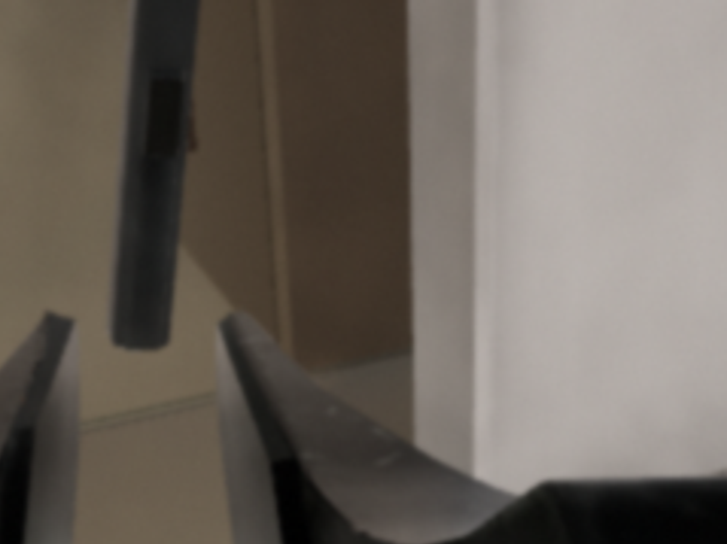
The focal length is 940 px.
### The dark grey slim bar at pixel x=174, y=28 closer than 0.09 meters to the lens? True or false?
False

### Give me the depth of pixel x=159, y=141. (Unit: m) Number only.
0.182

### Is the camera more than 0.3 meters away from pixel x=634, y=159? True or false?
False

### What's the camera depth reading for pixel x=442, y=496 (m)? Number only.
0.079

### In this picture, how far from the camera is pixel x=485, y=402 (m)? Number only.
0.158

### Tell me the distance from the camera to pixel x=567, y=399. (Unit: m) Number only.
0.186

### What's the straight distance from pixel x=442, y=262 over to pixel x=485, y=402 (m)? Number only.
0.023

### Which is more close to camera, pixel x=442, y=262 or pixel x=649, y=341?
pixel x=442, y=262

